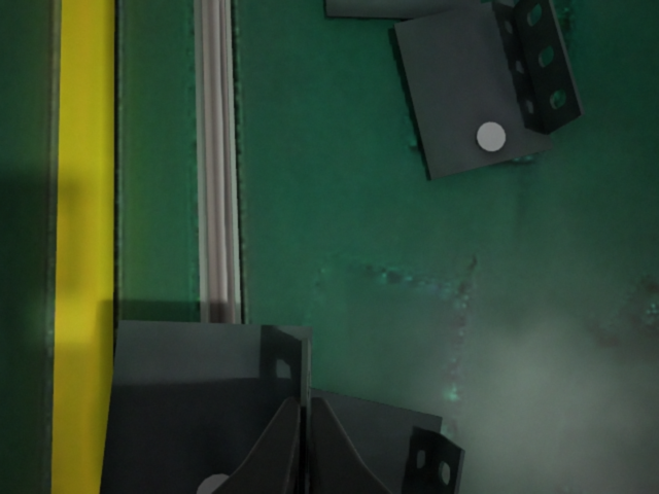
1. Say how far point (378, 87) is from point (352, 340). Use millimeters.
97 mm
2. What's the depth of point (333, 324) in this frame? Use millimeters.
179 mm
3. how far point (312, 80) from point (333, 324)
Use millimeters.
93 mm
